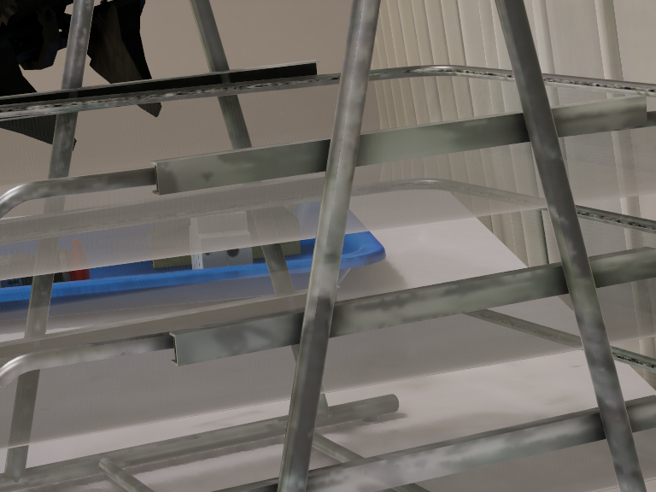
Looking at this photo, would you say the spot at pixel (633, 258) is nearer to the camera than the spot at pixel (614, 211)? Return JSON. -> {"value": true}
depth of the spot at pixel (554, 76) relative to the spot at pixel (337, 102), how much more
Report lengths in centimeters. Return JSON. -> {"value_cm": 22.0}
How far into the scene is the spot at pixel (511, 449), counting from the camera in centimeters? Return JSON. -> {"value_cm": 63.5}
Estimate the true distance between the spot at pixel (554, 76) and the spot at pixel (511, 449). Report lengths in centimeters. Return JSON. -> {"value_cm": 22.6}
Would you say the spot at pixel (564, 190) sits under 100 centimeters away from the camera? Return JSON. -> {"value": true}
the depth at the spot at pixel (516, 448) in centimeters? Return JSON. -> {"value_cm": 63.6}
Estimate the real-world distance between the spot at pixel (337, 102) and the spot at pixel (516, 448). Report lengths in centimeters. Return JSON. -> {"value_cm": 13.9}
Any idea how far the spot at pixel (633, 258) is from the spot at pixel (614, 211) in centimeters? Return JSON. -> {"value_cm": 45.0}
